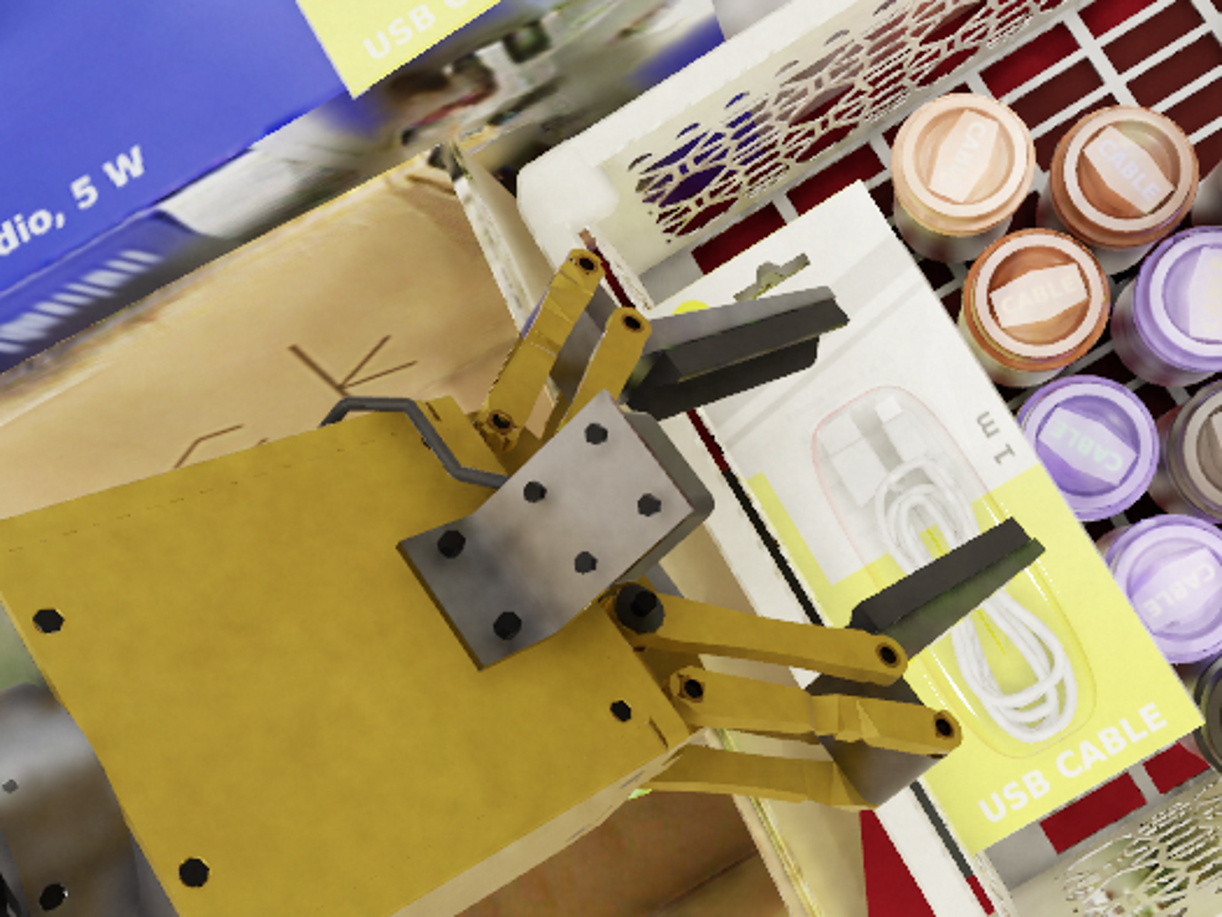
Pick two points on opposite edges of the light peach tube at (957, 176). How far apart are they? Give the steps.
Physical size ≈ 5.0 cm
Endpoints: (894, 145), (1018, 206)
Size in the image = sqrt((1018 - 894)^2 + (206 - 145)^2) = 138 px
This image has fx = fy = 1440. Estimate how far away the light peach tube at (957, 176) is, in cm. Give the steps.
Distance = focal length * physical size / size in the image = 1440 * 5.0 / 138 = 52.2 cm
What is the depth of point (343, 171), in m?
0.475
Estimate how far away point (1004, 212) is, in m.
0.518
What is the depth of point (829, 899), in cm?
41.3
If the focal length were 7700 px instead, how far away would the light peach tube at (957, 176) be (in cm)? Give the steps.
Distance = focal length * physical size / size in the image = 7700 * 5.0 / 138 = 279.0 cm
